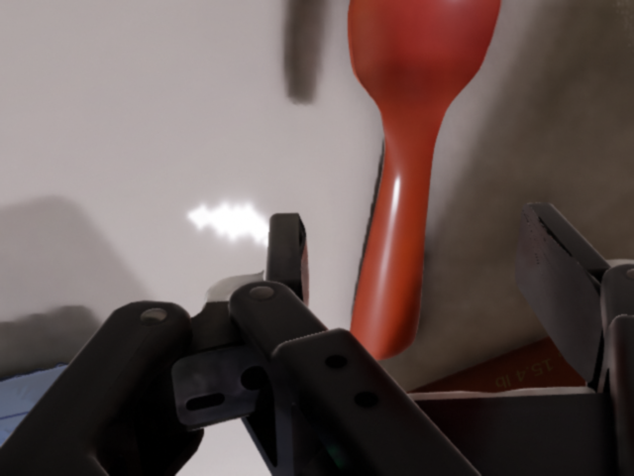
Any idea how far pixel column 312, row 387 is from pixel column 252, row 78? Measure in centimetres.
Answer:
About 9.8 cm.
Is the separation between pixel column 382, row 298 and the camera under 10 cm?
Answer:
No.
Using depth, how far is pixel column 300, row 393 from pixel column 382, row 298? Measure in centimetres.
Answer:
About 12.3 cm.
